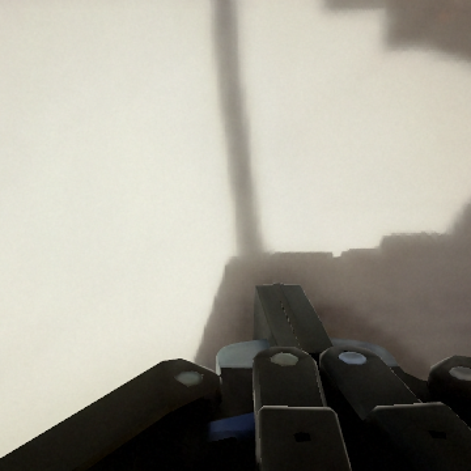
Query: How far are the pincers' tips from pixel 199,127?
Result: Around 6.9 centimeters, I'd say.
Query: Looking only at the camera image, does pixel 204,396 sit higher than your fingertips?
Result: No.
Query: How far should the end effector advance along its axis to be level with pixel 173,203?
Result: It's 3.3 centimeters.
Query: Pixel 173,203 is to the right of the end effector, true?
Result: No
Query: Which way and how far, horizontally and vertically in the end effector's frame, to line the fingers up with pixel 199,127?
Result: Shift 1.6 centimeters left and 4.1 centimeters up.
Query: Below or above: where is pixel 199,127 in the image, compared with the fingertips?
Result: In the image, pixel 199,127 is above the fingertips.
